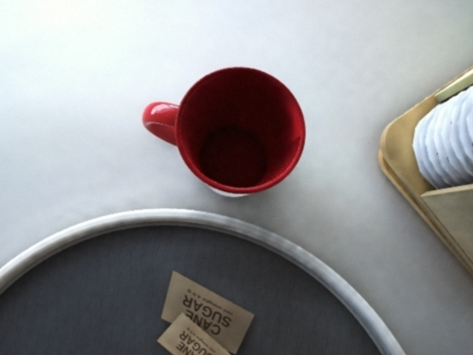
Prompt: Find the true width of the white red mug located at (x=218, y=126). (in centimetres) Roughly is fine.
Response: Approx. 9cm

Prompt: How long would a straight line from the white red mug located at (x=218, y=126) to the beige sugar packet located at (x=233, y=326) be, in centimetres? Roughly is fine.
Response: Approx. 18cm

